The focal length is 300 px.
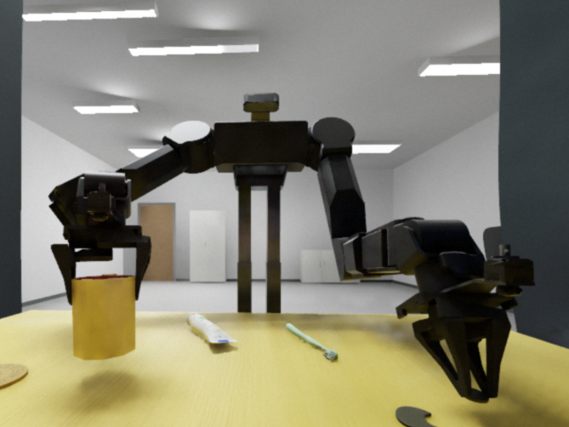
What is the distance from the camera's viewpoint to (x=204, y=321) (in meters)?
0.562

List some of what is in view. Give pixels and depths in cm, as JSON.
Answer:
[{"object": "white toothpaste tube", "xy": [199, 321], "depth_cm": 57.4}, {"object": "beige cup", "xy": [97, 332], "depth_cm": 33.2}, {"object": "black crescent", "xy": [415, 418], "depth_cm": 31.5}]

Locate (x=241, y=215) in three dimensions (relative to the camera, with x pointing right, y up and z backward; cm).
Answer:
(-15.4, -1.5, -96.8)

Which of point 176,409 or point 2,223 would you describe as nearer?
point 176,409

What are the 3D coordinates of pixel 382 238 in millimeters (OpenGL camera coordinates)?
(146, -46, -512)

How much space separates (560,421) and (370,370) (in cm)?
19.3

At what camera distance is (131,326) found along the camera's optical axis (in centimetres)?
36.8

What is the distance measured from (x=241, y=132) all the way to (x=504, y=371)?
2.458ft

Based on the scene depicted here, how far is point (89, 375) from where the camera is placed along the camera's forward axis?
0.359m

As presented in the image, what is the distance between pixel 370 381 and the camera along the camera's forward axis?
407 mm

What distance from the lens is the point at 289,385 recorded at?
0.376 metres

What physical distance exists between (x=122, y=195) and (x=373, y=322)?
624 mm

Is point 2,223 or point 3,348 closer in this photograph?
point 3,348

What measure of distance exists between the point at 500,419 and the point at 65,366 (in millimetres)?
559

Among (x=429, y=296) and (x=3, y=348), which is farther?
(x=3, y=348)

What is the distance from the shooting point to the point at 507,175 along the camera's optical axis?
1258 millimetres

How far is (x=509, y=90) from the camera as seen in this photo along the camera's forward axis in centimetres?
129.9

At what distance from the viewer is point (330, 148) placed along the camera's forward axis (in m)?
0.859
